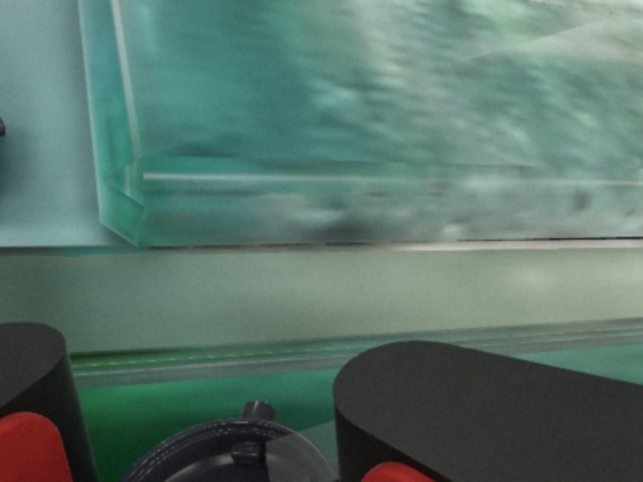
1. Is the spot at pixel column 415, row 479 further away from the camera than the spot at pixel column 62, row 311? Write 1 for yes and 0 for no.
0
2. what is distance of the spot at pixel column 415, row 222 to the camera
25.9 centimeters
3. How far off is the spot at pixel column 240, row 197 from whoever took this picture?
23.0 centimeters
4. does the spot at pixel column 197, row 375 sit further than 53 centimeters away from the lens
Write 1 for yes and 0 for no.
0
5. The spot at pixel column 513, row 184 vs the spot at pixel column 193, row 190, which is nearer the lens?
the spot at pixel column 193, row 190
